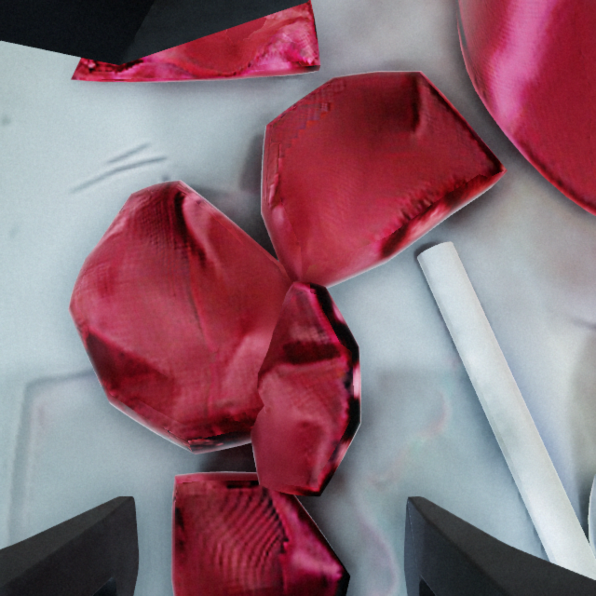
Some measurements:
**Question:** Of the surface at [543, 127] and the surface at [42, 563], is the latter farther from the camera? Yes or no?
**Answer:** no

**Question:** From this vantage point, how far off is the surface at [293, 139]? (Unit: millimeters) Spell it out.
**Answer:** one hundred forty-three millimetres

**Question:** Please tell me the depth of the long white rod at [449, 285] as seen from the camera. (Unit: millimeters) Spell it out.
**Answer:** one hundred forty millimetres

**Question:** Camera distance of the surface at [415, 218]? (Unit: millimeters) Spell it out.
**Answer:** one hundred thirty-eight millimetres

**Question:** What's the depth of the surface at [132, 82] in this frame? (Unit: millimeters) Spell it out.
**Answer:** one hundred fifty-six millimetres

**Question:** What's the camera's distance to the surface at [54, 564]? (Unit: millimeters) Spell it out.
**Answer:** eighty-five millimetres

